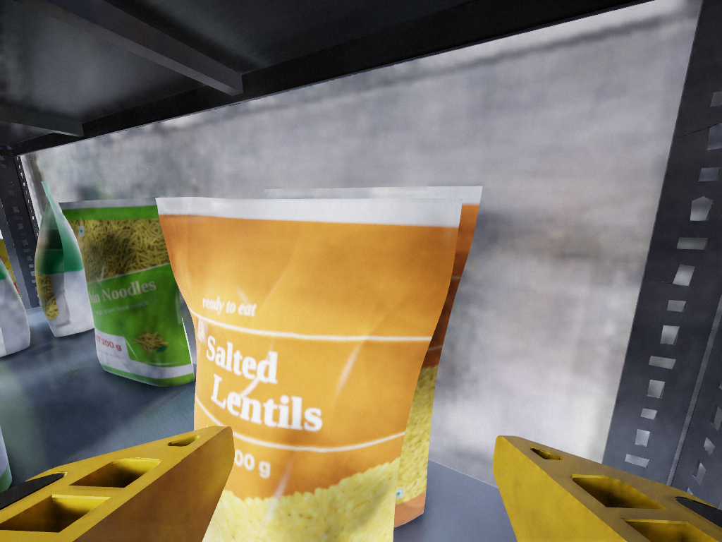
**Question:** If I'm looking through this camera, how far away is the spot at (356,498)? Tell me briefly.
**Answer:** About 11.7 cm from the camera.

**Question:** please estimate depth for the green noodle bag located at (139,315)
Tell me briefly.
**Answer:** Maybe 34.6 cm.

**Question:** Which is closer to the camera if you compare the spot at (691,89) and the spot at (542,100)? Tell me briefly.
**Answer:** The spot at (691,89) is the nearer one.

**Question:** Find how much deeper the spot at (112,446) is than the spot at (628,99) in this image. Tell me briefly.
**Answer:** Close to 9.6 cm.

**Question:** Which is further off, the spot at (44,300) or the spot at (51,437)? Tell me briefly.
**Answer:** The spot at (44,300) is farther.

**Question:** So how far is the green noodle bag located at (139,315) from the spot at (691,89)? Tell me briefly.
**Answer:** 53.4 cm

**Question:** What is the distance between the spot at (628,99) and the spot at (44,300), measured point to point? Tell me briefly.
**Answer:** They're about 84.8 cm apart.

